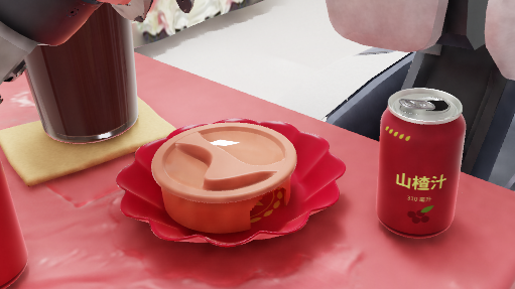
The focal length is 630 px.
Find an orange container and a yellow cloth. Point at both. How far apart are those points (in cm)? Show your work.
Orange container: pixel (253, 159), depth ≈ 57.5 cm
Yellow cloth: pixel (29, 141), depth ≈ 65.2 cm
Difference across the image ≈ 23.8 cm
Depth difference = 65.2 - 57.5 = 7.7 cm
Straight-line distance = √(difference across the image² + depth difference²) = √(23.8² + 7.7²) = 25.0 cm
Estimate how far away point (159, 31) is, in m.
2.057
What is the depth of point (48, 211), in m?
0.564
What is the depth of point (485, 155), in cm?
99.7
